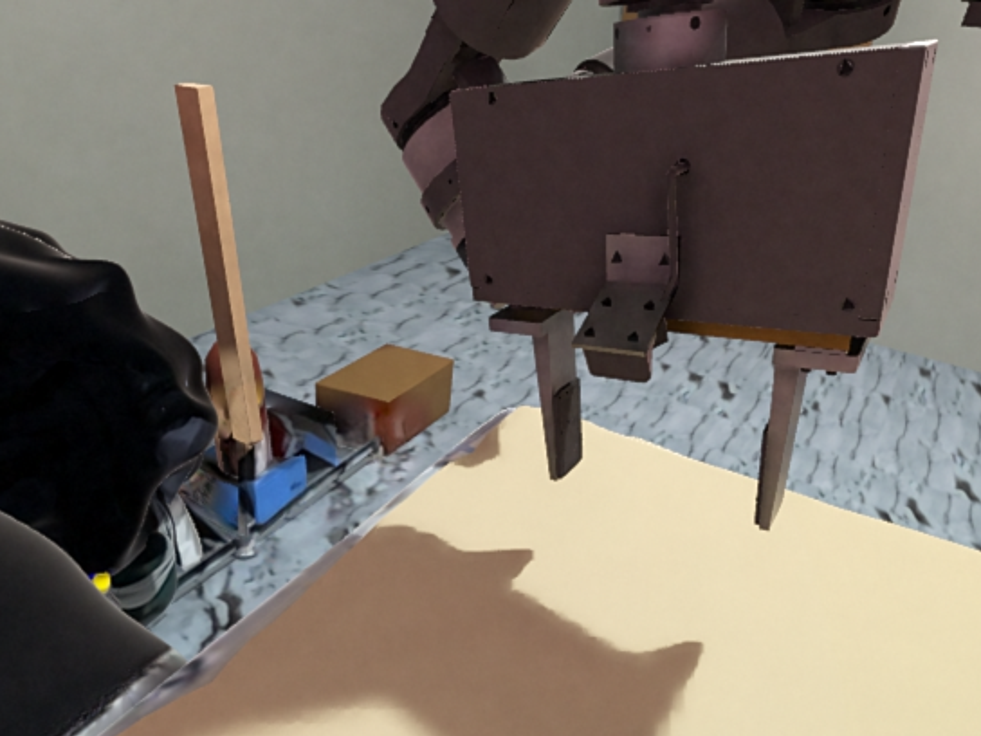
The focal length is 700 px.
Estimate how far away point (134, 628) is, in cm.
57.5
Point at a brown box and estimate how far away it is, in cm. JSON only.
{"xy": [394, 397], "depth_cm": 165.9}
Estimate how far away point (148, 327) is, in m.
1.051
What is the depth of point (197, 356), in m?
1.149
